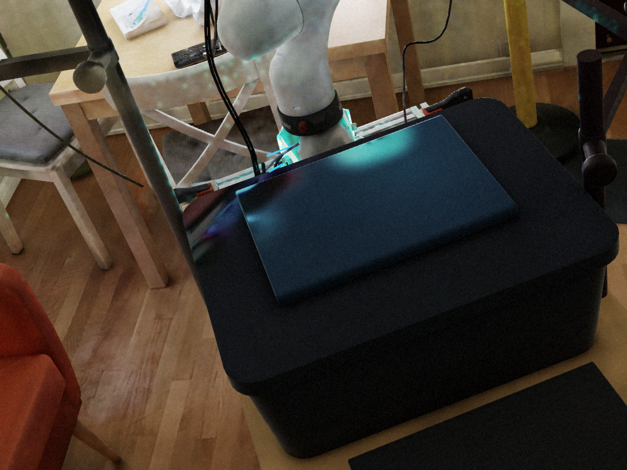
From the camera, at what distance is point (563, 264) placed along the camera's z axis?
1163 mm

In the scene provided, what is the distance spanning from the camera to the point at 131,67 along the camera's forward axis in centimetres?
234.3

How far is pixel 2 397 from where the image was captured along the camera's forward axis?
6.306ft

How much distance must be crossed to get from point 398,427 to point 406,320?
0.750ft

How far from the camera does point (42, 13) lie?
3.260m

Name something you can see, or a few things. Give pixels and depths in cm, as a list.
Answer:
- white book (132, 15): 253.2 cm
- laptop computer (397, 182): 133.5 cm
- black remote control (195, 54): 225.6 cm

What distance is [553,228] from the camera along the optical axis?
3.987ft

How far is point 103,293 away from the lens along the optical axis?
284.8cm

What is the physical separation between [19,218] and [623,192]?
2.119m

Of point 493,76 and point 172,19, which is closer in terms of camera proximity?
point 172,19

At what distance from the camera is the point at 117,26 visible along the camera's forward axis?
8.399 feet

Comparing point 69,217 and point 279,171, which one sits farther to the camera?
point 69,217

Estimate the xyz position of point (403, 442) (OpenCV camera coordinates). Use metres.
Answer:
(0.119, 0.275, 1.173)

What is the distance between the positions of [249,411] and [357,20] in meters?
1.203

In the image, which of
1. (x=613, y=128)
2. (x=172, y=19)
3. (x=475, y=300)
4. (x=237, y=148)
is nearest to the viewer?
(x=475, y=300)

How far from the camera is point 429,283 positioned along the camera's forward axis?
3.910ft

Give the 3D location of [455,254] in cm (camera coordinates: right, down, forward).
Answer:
(19.6, 2.7, 122.1)
